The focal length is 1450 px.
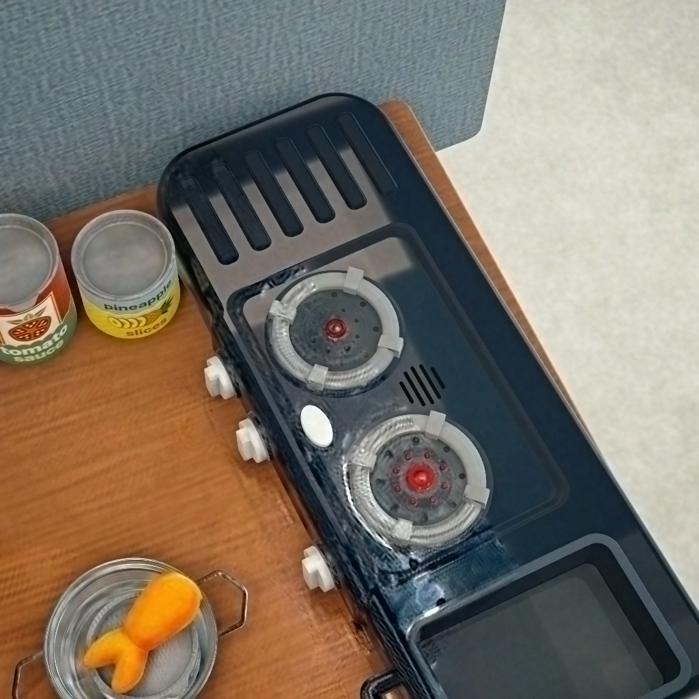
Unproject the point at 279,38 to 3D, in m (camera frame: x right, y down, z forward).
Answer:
(-0.046, -0.205, 0.957)

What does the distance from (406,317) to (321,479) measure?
0.124 m

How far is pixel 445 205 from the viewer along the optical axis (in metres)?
1.021

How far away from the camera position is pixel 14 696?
0.837m

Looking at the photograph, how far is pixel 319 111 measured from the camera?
39.37 inches

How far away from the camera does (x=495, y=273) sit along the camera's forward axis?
998 millimetres

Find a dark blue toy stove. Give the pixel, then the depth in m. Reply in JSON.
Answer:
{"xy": [446, 410], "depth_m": 0.908}

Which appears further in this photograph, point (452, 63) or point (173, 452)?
point (452, 63)

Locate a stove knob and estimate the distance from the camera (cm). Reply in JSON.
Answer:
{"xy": [246, 437], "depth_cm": 90.6}

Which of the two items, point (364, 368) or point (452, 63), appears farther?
point (452, 63)

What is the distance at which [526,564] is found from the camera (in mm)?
863

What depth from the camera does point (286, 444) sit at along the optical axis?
2.930 feet

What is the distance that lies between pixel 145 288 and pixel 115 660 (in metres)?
0.237

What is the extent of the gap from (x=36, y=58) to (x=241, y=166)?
167 mm

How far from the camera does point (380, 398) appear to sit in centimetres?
91.0

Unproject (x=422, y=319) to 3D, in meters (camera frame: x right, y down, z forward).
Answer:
(0.047, -0.020, 0.936)

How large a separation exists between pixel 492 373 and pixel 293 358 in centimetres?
12.6

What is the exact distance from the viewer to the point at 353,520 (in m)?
0.875

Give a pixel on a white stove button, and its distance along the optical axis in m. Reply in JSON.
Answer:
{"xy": [320, 424], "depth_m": 0.897}

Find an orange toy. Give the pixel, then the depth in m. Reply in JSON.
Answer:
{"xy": [174, 611], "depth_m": 0.834}

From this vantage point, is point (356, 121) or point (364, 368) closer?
point (364, 368)
